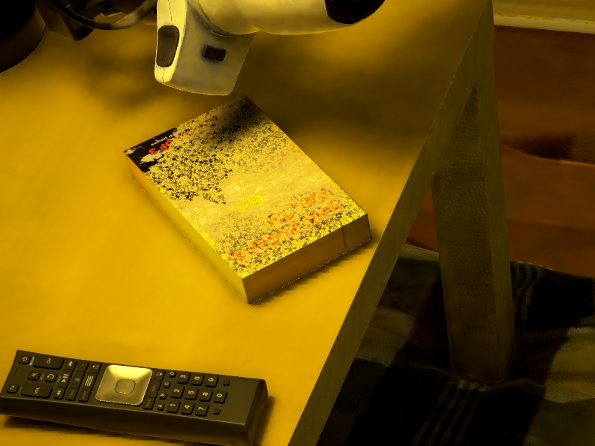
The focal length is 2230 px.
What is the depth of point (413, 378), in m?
2.07
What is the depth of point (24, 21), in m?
1.82
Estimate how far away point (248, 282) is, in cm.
159.6
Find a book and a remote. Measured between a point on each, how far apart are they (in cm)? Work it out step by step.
Book: at (279, 198), depth ≈ 164.4 cm
Remote: at (51, 390), depth ≈ 153.4 cm
Offset in the image plane ≈ 20.1 cm
Depth offset = 164.4 - 153.4 = 11.0 cm
Straight-line distance = √(offset in the image plane² + depth offset²) = √(20.1² + 11.0²) = 22.9 cm
